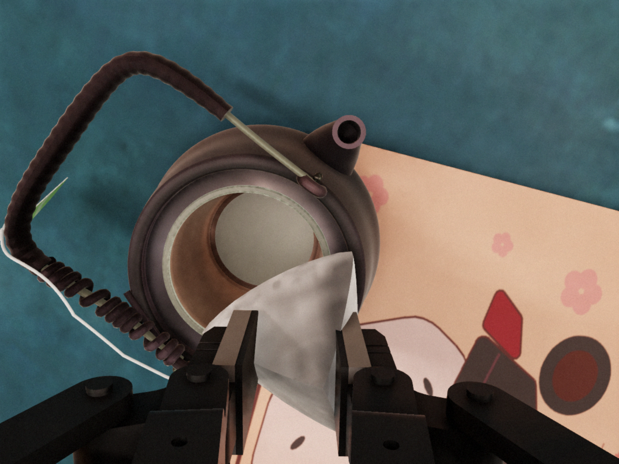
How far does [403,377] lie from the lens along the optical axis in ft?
0.37

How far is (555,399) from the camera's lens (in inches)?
10.37

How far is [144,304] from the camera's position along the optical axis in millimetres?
186

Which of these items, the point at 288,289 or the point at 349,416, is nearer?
the point at 349,416

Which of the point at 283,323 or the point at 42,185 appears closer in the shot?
the point at 283,323

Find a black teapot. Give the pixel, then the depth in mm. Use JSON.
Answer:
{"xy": [335, 186], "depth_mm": 183}

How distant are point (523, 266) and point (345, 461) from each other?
0.13 metres

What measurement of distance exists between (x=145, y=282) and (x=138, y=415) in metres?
0.09

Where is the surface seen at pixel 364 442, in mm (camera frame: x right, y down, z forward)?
(8, 32, 83)

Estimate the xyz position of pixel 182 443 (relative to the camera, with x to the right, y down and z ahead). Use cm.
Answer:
(-1.9, 3.2, 8.4)

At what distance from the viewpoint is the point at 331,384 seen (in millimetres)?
136

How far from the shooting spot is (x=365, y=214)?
202 mm

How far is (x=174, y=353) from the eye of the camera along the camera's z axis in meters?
0.18

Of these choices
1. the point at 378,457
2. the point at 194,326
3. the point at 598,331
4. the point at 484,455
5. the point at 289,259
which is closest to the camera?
the point at 378,457

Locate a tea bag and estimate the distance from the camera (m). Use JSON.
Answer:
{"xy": [291, 373], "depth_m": 0.139}

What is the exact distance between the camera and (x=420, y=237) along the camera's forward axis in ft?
0.81

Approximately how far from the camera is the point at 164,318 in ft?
0.63

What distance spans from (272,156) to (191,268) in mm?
61

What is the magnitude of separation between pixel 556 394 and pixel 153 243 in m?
0.20
